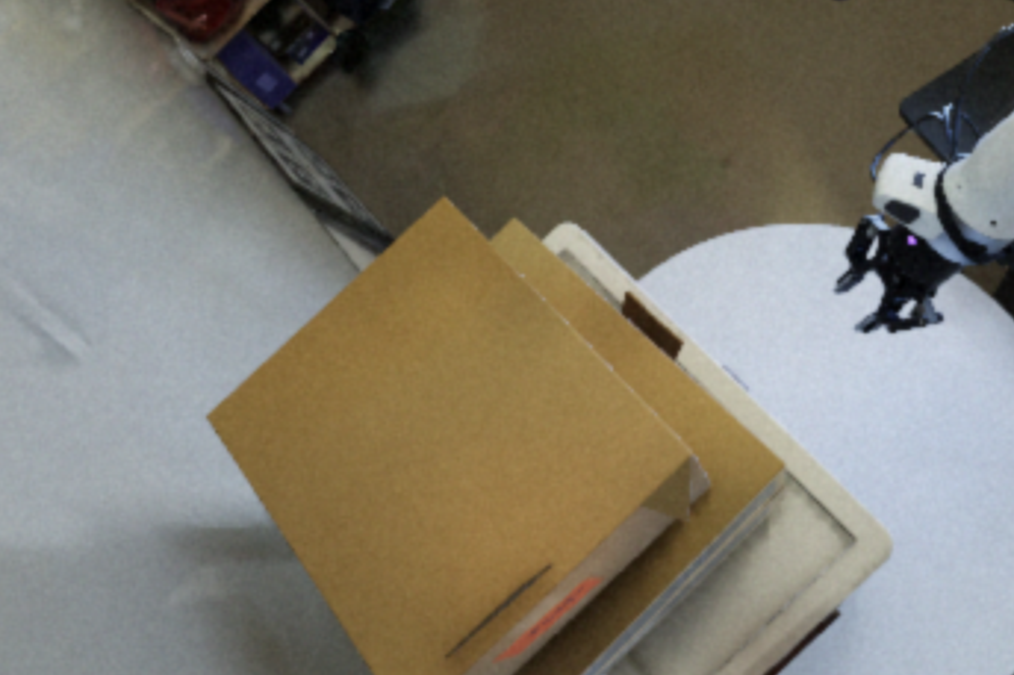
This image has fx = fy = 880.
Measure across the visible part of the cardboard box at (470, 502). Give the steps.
Real span ~ 27.8 cm
Edges: (306, 324), (574, 615)
Span in pixels = sqrt((574 - 306)**2 + (615 - 324)**2) = 396 px
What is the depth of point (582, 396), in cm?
56.6
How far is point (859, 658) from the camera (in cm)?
148.5
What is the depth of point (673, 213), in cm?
262.0
